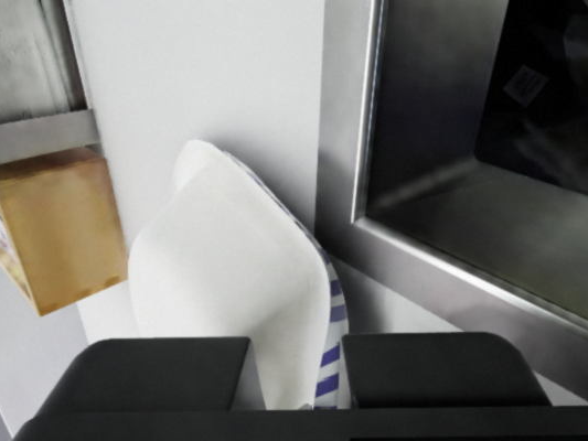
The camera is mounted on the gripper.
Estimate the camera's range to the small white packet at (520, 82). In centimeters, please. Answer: I'd say 36.7 cm.
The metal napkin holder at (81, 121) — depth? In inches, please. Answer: Its depth is about 10.4 in.
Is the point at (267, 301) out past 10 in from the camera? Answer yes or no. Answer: No.
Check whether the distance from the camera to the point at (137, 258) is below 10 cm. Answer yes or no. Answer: No.
